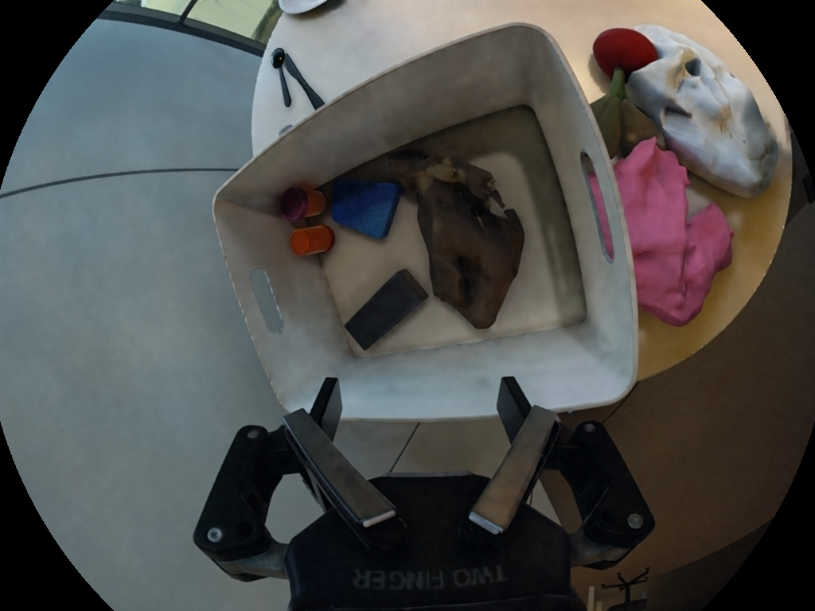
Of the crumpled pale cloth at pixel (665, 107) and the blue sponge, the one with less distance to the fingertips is the blue sponge.
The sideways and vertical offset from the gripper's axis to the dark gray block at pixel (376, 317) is 0.048 metres left and 0.048 metres down.
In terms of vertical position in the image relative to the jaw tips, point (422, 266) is further up.
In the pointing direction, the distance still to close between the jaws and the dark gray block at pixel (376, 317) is 0.227 metres.
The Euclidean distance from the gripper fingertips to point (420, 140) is 0.299 metres.
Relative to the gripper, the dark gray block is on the left.
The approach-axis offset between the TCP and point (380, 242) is 0.258 metres.
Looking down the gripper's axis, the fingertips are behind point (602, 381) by 0.034 metres.
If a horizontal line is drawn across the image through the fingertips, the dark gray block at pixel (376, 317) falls above it.
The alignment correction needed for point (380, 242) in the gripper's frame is 0.043 metres left and 0.050 metres up.
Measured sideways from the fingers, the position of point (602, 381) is 0.158 metres right.
